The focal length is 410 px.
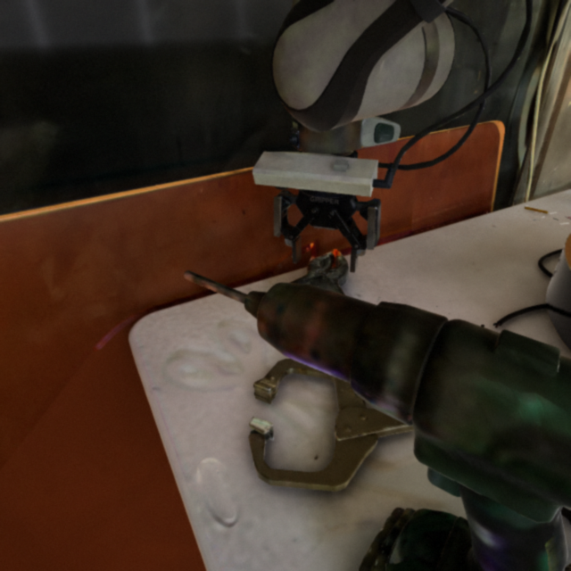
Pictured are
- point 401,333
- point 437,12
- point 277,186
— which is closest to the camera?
point 401,333

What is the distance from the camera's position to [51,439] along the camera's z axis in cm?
59.6

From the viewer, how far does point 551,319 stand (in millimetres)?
537

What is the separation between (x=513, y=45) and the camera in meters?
0.796

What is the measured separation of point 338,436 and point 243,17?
1.681 feet

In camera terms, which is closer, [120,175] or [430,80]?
[430,80]

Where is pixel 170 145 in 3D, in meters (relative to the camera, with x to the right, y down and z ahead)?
(-0.154, -0.187, 0.550)

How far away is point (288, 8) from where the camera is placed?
547mm

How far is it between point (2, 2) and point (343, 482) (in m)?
0.553

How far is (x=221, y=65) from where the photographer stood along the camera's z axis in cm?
53.6

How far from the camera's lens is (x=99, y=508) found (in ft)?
2.231

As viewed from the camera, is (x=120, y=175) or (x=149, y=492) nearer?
(x=120, y=175)

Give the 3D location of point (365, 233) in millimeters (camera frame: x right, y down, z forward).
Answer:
(149, -98, 768)

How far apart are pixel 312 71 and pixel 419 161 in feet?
1.694

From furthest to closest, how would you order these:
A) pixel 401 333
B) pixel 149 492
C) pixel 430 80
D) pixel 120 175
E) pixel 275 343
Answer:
1. pixel 149 492
2. pixel 120 175
3. pixel 430 80
4. pixel 275 343
5. pixel 401 333

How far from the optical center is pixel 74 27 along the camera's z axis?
0.441 m

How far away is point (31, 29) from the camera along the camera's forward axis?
42.4 centimetres

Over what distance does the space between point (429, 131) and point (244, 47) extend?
0.307 metres

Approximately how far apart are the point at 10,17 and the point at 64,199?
190 mm

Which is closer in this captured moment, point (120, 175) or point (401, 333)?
point (401, 333)

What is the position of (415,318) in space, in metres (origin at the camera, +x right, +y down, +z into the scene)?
(0.058, 0.015, 0.185)

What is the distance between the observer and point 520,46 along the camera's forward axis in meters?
0.311

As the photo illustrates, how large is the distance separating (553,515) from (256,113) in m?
0.563
